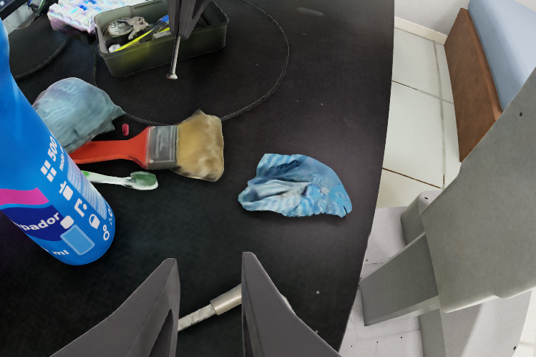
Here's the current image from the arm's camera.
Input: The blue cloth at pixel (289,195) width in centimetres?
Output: 8.6
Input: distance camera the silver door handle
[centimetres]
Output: 22.1
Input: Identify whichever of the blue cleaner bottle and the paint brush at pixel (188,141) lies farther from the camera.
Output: paint brush
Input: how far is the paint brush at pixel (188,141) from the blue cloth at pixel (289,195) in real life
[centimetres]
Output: 10.4
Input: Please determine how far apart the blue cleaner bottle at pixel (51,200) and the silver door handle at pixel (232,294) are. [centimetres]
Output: 13.9
